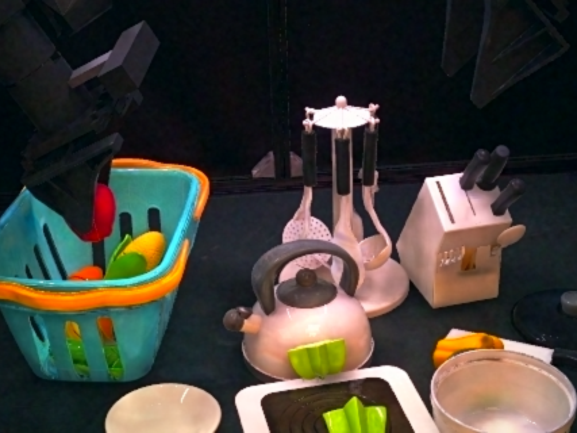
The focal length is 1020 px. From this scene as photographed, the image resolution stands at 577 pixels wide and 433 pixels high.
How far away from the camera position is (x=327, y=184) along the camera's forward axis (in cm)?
131.0

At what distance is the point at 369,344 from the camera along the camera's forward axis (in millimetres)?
954

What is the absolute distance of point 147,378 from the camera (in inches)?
37.63

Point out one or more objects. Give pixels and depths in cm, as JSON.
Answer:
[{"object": "toy kitchen knife", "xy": [480, 154], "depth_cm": 96.3}, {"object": "toy basket", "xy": [16, 244], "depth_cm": 98.1}, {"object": "toy kettle", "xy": [261, 336], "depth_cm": 93.3}]

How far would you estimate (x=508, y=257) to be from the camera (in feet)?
3.741

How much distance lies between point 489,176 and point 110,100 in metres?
0.371

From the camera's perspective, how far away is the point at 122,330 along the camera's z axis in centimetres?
90.0

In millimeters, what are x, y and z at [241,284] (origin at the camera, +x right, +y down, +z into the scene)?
(-51, 74, 1104)

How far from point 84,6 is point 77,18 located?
0.012 m

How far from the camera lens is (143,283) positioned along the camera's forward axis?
34.06 inches

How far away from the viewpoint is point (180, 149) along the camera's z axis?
1290 millimetres

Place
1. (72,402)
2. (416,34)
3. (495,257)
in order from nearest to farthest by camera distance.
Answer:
(72,402) → (495,257) → (416,34)

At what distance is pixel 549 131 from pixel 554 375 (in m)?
0.550

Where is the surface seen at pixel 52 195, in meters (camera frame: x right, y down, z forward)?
(-0.218, -0.019, 0.940)

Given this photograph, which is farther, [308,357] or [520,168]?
[520,168]

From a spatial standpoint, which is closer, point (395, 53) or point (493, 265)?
point (493, 265)

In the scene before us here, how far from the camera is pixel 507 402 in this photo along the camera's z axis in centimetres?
89.0

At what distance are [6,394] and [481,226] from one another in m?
0.476
